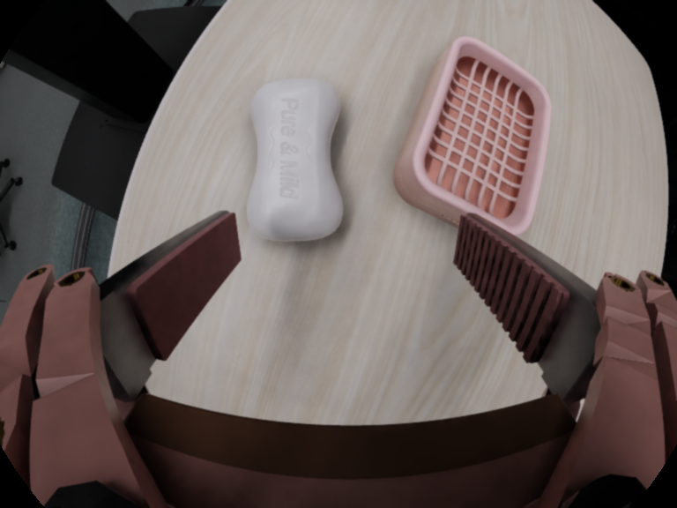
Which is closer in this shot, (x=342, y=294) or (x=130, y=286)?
(x=130, y=286)

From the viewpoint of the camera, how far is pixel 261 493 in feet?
0.044

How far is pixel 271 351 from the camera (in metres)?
0.159

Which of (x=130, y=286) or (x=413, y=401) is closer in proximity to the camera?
(x=130, y=286)

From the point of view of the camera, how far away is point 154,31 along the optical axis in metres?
0.403

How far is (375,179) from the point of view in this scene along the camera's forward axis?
15.4 cm

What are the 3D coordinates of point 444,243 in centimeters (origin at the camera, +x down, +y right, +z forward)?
(-0.6, 6.6, 15.7)

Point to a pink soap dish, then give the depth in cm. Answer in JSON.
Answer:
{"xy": [477, 142], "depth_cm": 15.2}

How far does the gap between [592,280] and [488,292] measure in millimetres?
211

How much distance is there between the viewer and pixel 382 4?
0.472 ft

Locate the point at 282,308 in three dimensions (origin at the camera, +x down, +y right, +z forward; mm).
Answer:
(33, -34, 157)

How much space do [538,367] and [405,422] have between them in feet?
0.403

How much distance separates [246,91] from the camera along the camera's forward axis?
14.7 cm

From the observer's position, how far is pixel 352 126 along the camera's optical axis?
0.495 ft

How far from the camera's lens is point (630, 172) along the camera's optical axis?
16.0 cm

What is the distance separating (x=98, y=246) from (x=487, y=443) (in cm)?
119.7

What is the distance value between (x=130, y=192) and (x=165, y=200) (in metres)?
0.036

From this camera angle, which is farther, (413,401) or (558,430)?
(413,401)
